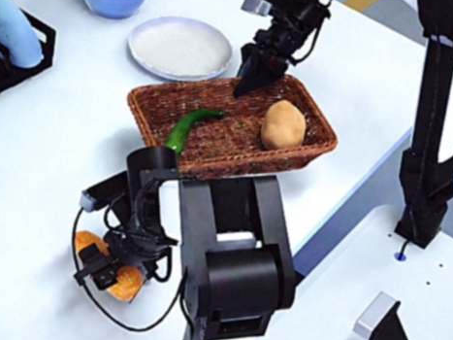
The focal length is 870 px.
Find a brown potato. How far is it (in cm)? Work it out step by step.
Location: (278, 123)
Opposite edges: (261, 125), (305, 125)
Size in the image = 305 - 261 = 44 px
Actual size ≈ 6.5 cm
Depth = focal length * actual size / size in the image = 870 * 6.5 / 44 = 128.5 cm
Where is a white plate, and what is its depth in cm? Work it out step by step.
Location: (153, 47)
Opposite edges: (129, 48), (232, 48)
Size in the image = 232 - 129 = 103 px
Actual size ≈ 19.1 cm
Depth = focal length * actual size / size in the image = 870 * 19.1 / 103 = 161.3 cm
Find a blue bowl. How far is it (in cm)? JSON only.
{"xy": [115, 8], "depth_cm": 163.3}
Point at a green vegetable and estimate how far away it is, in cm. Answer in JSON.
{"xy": [177, 138], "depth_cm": 125.9}
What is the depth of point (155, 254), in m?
1.060
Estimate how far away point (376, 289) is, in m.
1.279
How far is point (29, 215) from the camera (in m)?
1.259
